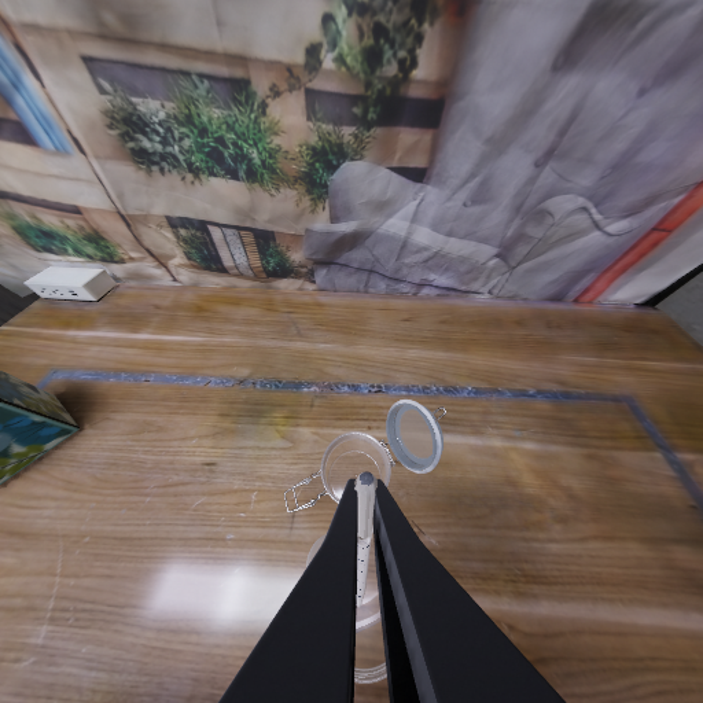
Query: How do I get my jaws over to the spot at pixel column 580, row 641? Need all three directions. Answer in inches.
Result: 9.0 in to the right, 10.8 in down, 2.9 in forward
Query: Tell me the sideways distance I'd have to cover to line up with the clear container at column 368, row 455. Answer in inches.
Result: 0.8 in to the right
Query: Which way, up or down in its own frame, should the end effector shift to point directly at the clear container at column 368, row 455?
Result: down
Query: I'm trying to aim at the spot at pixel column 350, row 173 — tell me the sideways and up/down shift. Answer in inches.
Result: 0.2 in to the left, 9.6 in up
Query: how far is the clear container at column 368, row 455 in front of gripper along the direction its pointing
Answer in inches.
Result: 8.6 in
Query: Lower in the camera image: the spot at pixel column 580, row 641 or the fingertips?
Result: the spot at pixel column 580, row 641
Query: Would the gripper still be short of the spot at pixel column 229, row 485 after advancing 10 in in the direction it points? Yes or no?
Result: no
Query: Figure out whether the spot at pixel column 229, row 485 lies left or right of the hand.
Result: left
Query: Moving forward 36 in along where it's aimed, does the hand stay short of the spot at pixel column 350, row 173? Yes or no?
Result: no
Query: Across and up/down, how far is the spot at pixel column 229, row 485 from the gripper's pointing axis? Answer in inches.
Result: 6.8 in to the left, 7.6 in down
